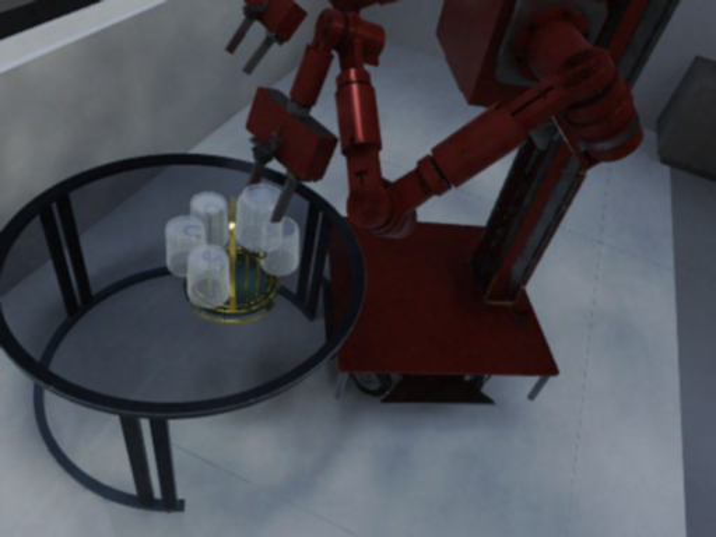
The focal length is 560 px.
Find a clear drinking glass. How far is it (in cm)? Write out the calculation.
Location: (204, 274)
Edge pixels: (209, 245), (209, 307)
Span in the image = 307 - 245 = 62 px
True span ~ 11.6 cm
Depth = focal length * true span / span in the image = 560 * 11.6 / 62 = 104.8 cm
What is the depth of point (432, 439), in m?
1.52
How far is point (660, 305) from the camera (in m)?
2.08
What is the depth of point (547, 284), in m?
2.05
